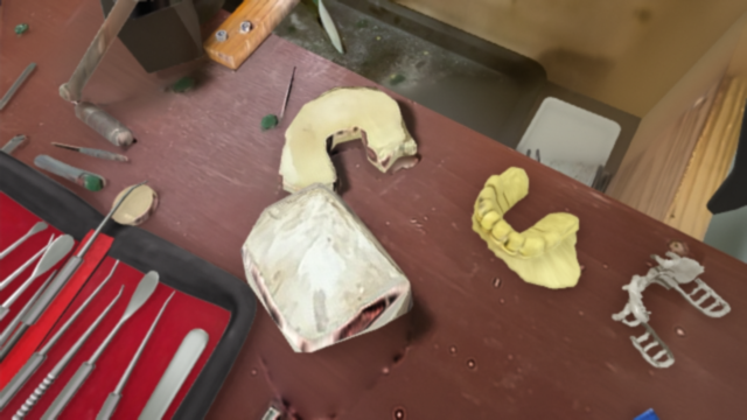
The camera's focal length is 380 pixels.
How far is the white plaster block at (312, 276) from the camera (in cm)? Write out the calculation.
True size ≈ 4.8 cm
Edge pixels: (266, 308), (373, 235)
Apparent size = √((373 − 266)² + (308 − 235)²) = 130 px
Depth = focal length × true size ÷ apparent size = 380 × 4.8 ÷ 130 = 14.0 cm
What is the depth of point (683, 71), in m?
0.340
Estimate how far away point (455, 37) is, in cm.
44.4
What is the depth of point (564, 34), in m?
0.376
